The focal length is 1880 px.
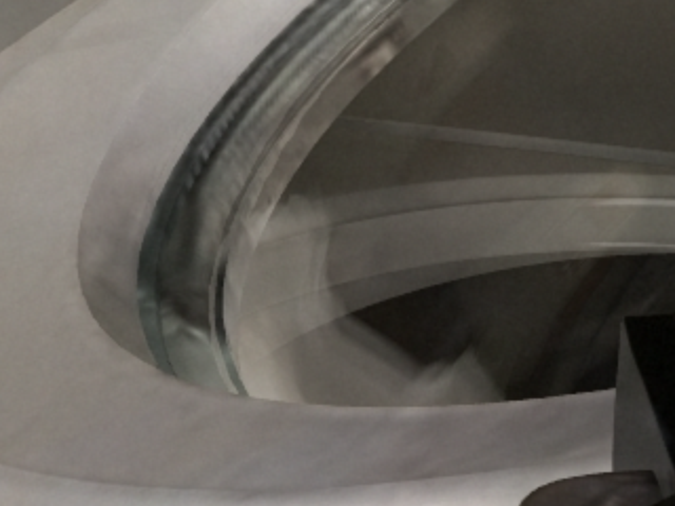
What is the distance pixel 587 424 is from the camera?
0.24m

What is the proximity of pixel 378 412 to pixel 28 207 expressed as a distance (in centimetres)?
19.1

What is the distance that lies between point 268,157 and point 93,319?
13.8 centimetres

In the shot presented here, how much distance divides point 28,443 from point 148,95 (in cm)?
19.4

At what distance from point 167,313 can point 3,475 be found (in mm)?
117

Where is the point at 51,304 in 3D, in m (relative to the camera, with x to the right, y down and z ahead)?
(-0.059, 0.011, 0.389)

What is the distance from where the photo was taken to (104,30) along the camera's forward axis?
0.54 m

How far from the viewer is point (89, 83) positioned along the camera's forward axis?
51.3 cm

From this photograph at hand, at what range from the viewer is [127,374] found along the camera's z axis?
0.34 m

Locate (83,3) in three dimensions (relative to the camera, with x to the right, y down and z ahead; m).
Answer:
(-0.079, -0.078, 0.586)

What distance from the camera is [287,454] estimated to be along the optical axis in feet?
0.91

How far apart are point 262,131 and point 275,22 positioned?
5.0cm

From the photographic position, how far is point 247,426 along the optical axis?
293 millimetres

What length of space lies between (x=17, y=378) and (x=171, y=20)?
0.20 metres

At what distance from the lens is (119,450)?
0.992ft

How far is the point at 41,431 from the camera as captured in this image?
0.32 m

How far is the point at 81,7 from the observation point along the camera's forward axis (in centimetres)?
57.9

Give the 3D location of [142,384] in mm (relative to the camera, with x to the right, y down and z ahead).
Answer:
(-34, 23, 330)
